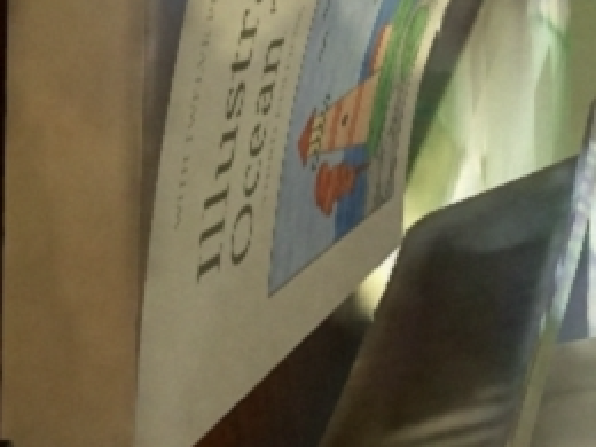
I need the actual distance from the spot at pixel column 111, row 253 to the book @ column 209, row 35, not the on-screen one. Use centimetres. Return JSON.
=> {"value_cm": 3.5}
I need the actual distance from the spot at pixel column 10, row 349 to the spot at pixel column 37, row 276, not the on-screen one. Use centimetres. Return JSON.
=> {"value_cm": 1.2}
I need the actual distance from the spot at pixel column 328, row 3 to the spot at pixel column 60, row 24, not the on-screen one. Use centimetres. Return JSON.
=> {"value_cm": 7.4}
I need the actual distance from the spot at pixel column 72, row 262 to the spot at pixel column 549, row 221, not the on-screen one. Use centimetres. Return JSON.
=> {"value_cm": 23.8}
